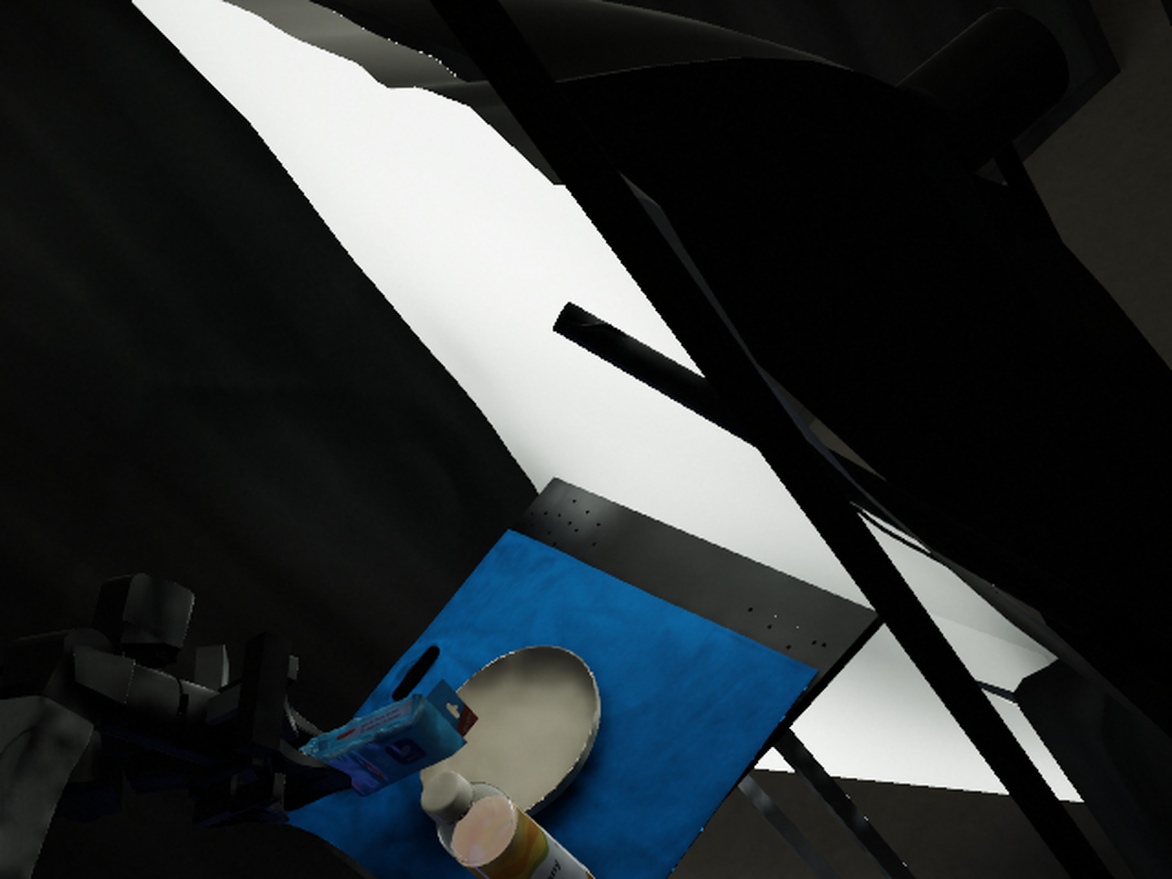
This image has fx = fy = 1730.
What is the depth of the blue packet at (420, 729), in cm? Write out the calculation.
Physical size ≈ 13.6 cm
Edge pixels: (335, 769), (468, 707)
Size in the image = √((468 - 335)² + (769 - 707)²) = 147 px
Distance from the camera = focal length × physical size / size in the image = 1730 × 13.6 / 147 = 160.1 cm
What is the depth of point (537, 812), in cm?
156.4
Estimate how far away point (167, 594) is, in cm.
134.6
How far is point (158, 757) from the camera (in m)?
1.579
